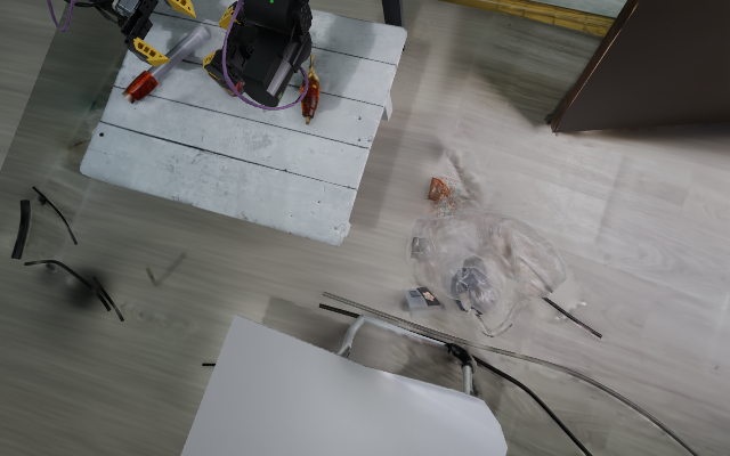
Question: What's the camera's distance to the small card box at pixel 424,300?
Answer: 1.16 metres.

Question: camera to the point at 455,410 longer than camera to the clear plastic bag at pixel 488,245?
Answer: No.

Question: What distance is the point at 392,454 from the camera at?
Answer: 0.90 metres.

Question: Need to know how much deeper the point at 288,428 is than the point at 280,73.
Answer: 0.26 metres.

Question: If I drew a straight line from the clear plastic bag at pixel 488,245 to the point at 345,380, how long would it be?
Answer: 0.46 metres.

Question: Give the depth of the point at 232,369 relative to the camera.
Answer: 0.98 metres.

Question: Find the depth of the point at 345,380.
Answer: 0.94 metres.

Question: i need the depth for the point at 589,97
Answer: 1.01 metres.

